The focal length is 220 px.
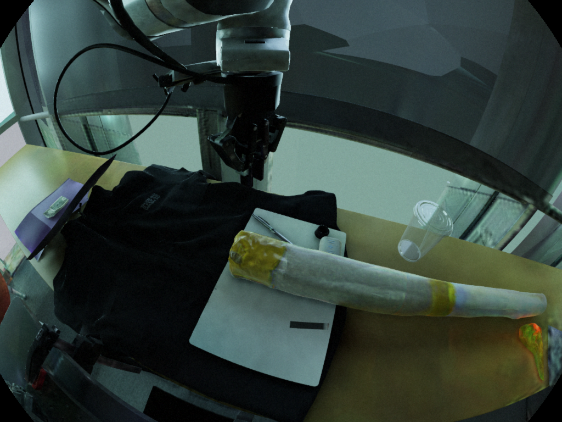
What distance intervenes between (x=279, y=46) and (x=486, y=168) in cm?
54.3

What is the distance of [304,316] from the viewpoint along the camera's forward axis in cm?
32.2

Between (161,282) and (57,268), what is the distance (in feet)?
1.012

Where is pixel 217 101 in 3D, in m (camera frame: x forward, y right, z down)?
(0.458, -0.146, -0.252)

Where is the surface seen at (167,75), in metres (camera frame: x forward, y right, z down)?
(0.226, -0.146, -0.175)

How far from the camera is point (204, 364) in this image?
0.848 feet

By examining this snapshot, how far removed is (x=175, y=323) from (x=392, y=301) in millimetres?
340

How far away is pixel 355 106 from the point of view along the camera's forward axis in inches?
15.85

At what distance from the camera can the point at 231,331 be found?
0.295 meters

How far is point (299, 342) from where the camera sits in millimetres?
291

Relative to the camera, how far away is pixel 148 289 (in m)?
0.331

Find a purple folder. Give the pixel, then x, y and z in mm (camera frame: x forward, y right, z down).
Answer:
(34, 234), at (347, -688, 65)

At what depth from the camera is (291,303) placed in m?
0.335

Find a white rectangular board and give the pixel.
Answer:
(251, 330)

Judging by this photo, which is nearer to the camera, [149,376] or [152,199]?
[152,199]

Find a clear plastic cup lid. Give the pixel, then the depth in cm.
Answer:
(442, 228), 34.3 cm

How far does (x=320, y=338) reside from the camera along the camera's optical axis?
0.297 meters

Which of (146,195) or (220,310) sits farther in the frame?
(146,195)

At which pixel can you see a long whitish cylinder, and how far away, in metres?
(294, 261), 0.322 metres

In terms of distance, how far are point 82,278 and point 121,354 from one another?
7.42 inches

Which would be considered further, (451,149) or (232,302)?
(451,149)
